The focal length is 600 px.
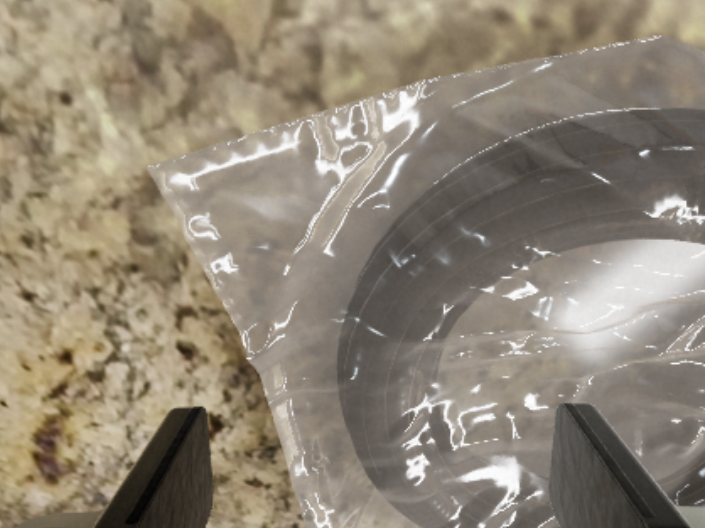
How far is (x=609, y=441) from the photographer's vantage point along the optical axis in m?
0.092

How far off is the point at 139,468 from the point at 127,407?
0.345ft

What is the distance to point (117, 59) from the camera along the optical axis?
14.1 cm

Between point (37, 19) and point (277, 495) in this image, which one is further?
point (277, 495)

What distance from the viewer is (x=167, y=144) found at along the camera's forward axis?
149 mm

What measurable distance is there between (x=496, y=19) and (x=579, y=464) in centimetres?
9.5

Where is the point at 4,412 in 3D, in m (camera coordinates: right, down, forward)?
(-0.108, 0.046, 0.186)

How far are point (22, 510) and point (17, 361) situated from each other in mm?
63

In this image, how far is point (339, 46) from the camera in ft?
0.453

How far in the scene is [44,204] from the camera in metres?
0.156

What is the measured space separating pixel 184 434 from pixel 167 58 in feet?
0.287

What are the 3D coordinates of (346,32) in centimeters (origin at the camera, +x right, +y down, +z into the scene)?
(-0.1, -5.1, 13.7)

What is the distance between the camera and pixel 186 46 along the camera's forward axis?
5.48 inches

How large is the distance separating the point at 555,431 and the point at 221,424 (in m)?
0.112

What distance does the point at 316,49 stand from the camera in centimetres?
13.9

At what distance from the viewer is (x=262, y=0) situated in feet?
0.442

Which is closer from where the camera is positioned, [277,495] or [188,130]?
[188,130]

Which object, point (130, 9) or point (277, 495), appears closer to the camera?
point (130, 9)

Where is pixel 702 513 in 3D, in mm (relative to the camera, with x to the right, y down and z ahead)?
(47, 34, 79)

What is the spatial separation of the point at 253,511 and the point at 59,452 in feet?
0.216

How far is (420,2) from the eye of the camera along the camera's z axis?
0.134 m
